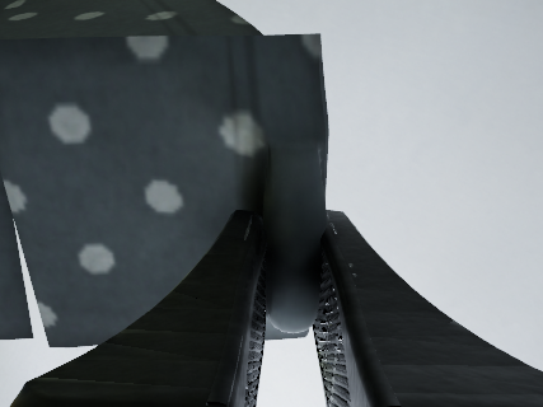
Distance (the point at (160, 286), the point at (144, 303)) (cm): 0.8
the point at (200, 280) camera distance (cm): 8.8
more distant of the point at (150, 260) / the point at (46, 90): point at (150, 260)
